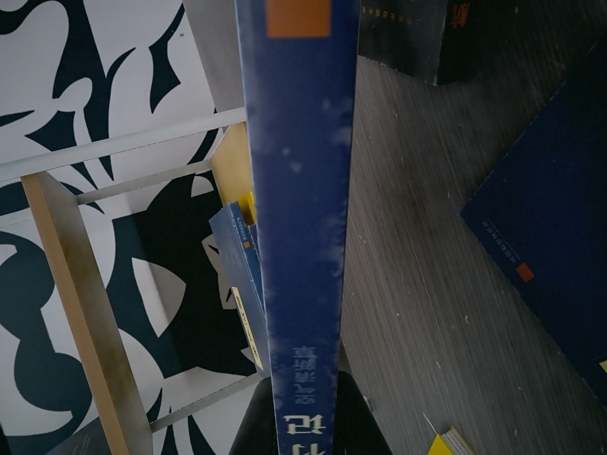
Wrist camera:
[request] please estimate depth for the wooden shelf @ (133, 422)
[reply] 38.5 cm
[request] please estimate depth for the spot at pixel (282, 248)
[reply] 4.3 cm
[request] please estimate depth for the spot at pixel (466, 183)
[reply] 20.2 cm
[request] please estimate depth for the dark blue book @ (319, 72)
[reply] 3.3 cm
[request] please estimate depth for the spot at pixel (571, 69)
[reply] 14.3 cm
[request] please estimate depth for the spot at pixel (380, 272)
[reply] 30.2 cm
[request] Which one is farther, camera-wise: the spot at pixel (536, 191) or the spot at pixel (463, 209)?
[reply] The spot at pixel (463, 209)
